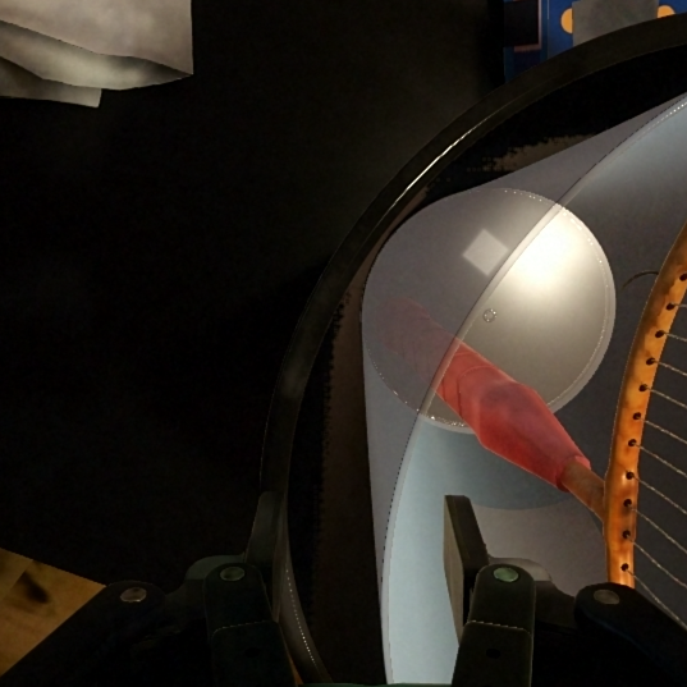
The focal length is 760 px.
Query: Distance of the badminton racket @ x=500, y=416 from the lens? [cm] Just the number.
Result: 27.4
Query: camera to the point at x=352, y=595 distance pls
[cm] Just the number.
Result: 28.3
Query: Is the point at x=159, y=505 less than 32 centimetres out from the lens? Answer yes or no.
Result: no
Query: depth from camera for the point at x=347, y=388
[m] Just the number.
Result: 0.385
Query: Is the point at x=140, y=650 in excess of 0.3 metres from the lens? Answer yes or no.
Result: no
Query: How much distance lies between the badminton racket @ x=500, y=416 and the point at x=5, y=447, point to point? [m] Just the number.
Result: 0.349
